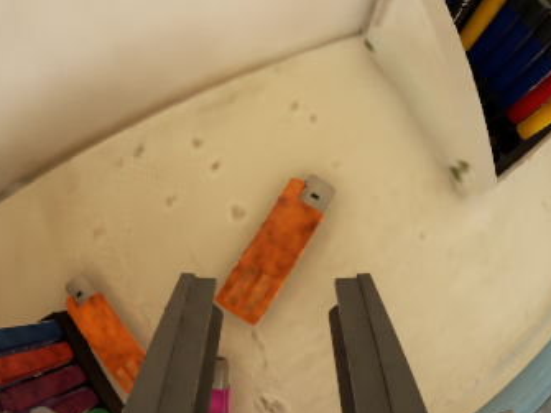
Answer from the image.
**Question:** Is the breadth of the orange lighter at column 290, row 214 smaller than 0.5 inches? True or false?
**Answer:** False

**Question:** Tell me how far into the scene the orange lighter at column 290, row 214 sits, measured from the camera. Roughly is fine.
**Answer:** 5 inches

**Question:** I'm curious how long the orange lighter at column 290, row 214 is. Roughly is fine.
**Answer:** 3 inches

